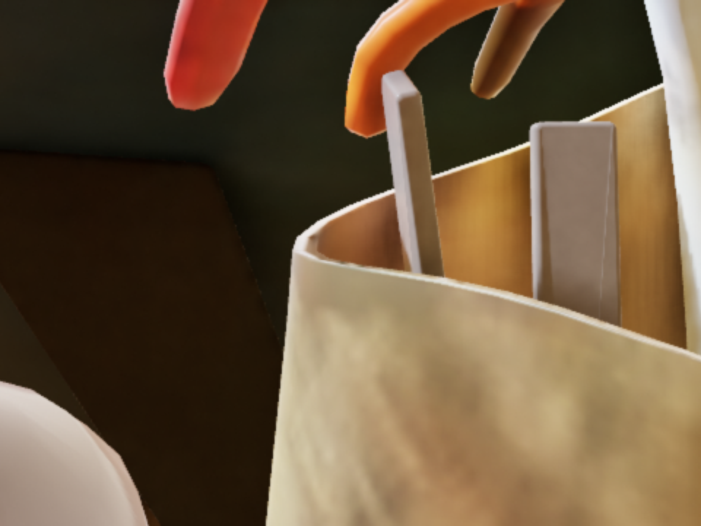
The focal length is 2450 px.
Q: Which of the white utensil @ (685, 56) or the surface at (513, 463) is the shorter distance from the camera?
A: The surface at (513, 463)
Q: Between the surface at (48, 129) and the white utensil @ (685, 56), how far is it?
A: 10.8 cm
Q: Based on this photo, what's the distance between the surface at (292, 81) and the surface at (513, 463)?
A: 11.2 cm
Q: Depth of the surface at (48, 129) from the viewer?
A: 36.2 cm
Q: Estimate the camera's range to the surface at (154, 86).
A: 35.2 cm
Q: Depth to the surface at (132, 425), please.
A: 36.9 cm
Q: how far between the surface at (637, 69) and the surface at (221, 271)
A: 7.0 cm
